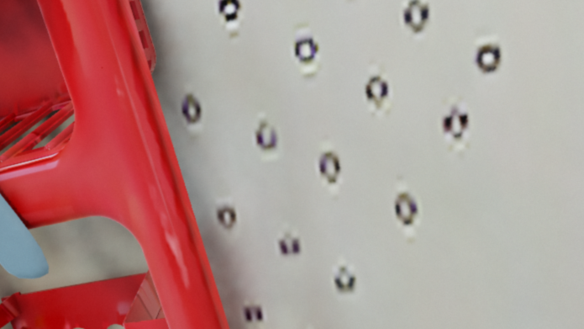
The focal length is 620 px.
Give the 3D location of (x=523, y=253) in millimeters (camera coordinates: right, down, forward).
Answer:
(72, 28, 201)

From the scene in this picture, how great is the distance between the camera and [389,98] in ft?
0.642

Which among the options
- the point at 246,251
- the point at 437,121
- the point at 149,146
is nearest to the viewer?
the point at 149,146

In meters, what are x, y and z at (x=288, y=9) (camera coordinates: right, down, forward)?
(-0.002, -0.047, 0.194)

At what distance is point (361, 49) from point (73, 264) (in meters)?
0.135

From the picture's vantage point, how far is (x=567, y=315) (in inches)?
8.04

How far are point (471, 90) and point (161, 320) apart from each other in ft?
0.373

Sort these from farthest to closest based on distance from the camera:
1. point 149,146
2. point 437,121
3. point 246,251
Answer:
point 246,251, point 437,121, point 149,146

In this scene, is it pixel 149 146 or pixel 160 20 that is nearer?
pixel 149 146

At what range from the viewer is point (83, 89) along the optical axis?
0.462ft

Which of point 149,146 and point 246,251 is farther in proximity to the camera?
point 246,251

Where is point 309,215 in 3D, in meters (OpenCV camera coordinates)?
(0.006, 0.018, 0.211)

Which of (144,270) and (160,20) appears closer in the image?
(160,20)

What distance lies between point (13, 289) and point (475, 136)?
0.610ft

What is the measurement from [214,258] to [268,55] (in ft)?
0.246

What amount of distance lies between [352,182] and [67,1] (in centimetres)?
10.6

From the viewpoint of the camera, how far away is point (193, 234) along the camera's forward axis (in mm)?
153

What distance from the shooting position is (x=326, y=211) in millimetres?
209

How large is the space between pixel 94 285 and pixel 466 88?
0.150 m

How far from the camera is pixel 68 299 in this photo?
0.235m

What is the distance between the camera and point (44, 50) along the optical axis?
0.685 ft

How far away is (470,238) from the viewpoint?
203mm

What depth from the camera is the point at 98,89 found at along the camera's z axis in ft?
0.460
